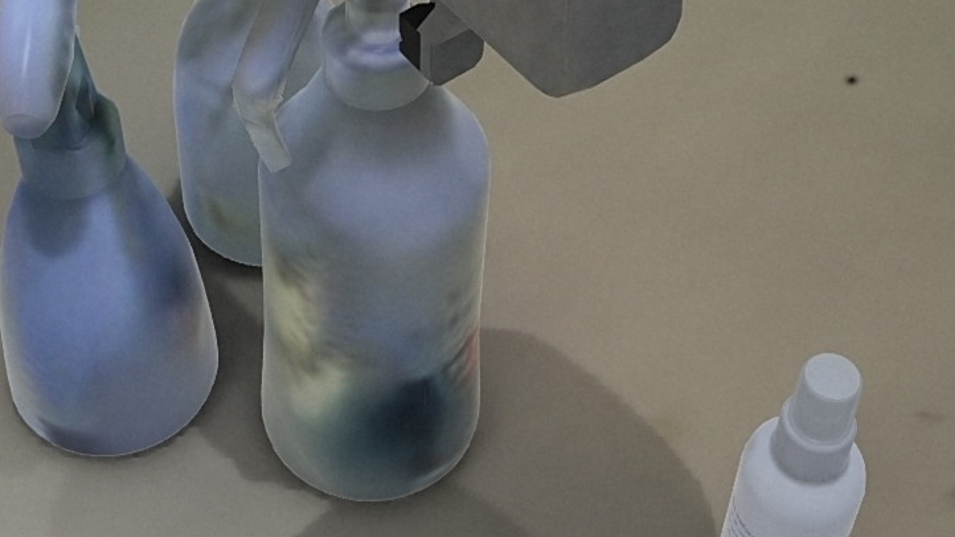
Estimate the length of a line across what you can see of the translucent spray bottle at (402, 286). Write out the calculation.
Actual size ≈ 6.9 cm
Opposite edges: (263, 280), (481, 290)
Size in pixels = √((481 − 263)² + (290 − 280)²) = 218 px
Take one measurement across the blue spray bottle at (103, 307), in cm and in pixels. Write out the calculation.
Actual size ≈ 7.0 cm
Opposite edges: (0, 330), (203, 286)
Size in pixels = √((203 − 0)² + (330 − 286)²) = 208 px
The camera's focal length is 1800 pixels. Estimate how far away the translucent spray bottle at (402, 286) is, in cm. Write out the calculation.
Distance from the camera = focal length × actual size / size in pixels = 1800 × 6.9 / 218 = 57.0 cm
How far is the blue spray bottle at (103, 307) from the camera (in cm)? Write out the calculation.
Distance from the camera = focal length × actual size / size in pixels = 1800 × 7.0 / 208 = 60.6 cm
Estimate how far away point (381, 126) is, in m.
0.516
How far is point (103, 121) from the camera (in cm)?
55.9
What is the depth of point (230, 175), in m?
0.655
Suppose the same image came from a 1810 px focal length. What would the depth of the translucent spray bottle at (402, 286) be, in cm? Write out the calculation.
Distance from the camera = focal length × actual size / size in pixels = 1810 × 6.9 / 218 = 57.3 cm
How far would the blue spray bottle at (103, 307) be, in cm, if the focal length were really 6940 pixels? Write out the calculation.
Distance from the camera = focal length × actual size / size in pixels = 6940 × 7.0 / 208 = 233.6 cm
